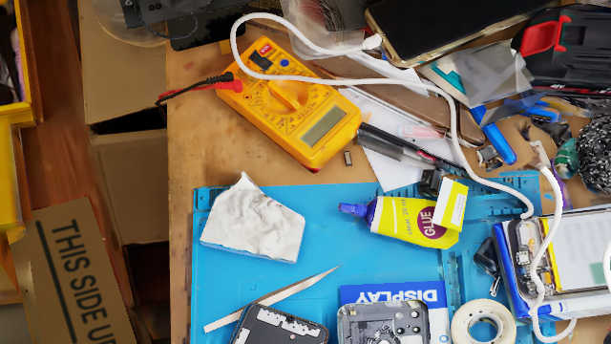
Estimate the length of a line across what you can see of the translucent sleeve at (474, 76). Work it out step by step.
Real size ~ 7.8 cm
Endpoints: (440, 87), (524, 60)
Apparent size = sqrt((524 - 440)**2 + (87 - 60)**2) = 88 px
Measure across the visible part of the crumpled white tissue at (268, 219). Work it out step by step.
Real size ~ 8.3 cm
Endpoints: (213, 205), (303, 228)
Apparent size = sqrt((303 - 213)**2 + (228 - 205)**2) = 93 px
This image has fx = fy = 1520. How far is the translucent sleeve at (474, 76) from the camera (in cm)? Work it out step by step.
Depth = focal length * real size / apparent size = 1520 * 7.8 / 88 = 134.7 cm
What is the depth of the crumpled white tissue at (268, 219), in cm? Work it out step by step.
Depth = focal length * real size / apparent size = 1520 * 8.3 / 93 = 135.7 cm
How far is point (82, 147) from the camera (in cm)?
211.1
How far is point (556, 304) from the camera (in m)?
1.250
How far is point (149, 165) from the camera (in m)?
1.948
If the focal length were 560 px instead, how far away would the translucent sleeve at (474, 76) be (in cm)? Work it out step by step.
Depth = focal length * real size / apparent size = 560 * 7.8 / 88 = 49.6 cm
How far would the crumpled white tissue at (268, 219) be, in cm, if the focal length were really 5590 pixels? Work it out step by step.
Depth = focal length * real size / apparent size = 5590 * 8.3 / 93 = 498.9 cm
